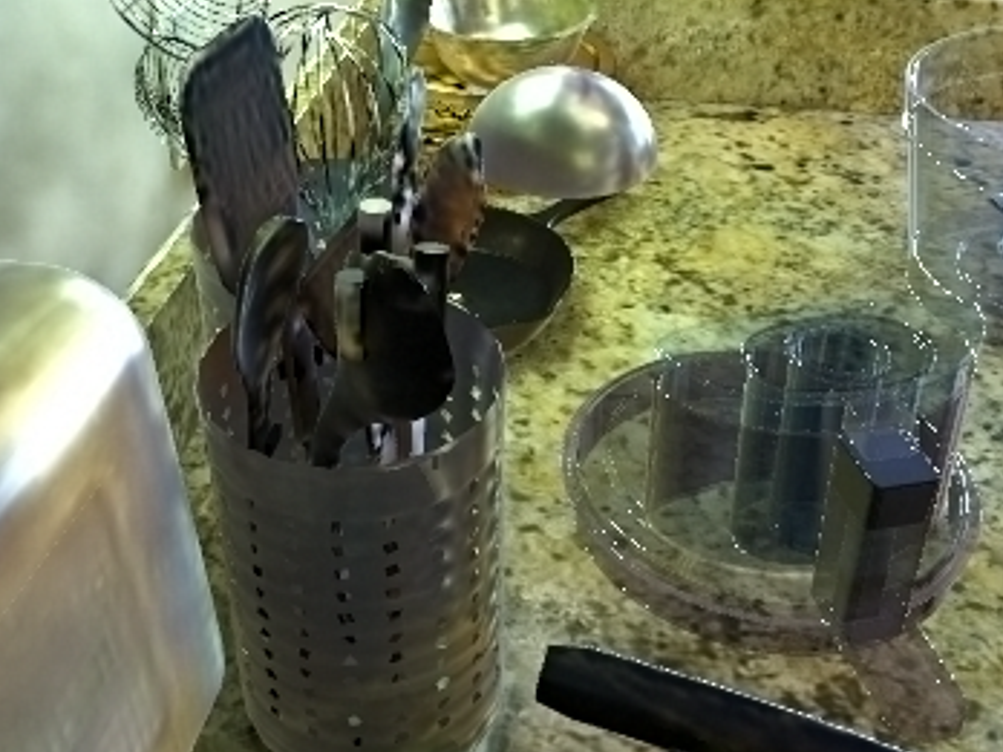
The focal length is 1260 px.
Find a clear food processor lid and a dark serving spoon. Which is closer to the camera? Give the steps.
Clear food processor lid: at (742, 574), depth ≈ 57.5 cm
Dark serving spoon: at (275, 257), depth ≈ 43.9 cm
Depths: 43.9 < 57.5
Answer: dark serving spoon
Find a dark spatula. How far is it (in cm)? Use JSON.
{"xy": [229, 151], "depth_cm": 47.3}
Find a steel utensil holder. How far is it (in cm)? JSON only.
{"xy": [465, 701], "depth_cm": 52.2}
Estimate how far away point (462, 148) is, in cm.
54.1
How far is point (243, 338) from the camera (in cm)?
44.1
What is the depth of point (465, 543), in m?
0.479
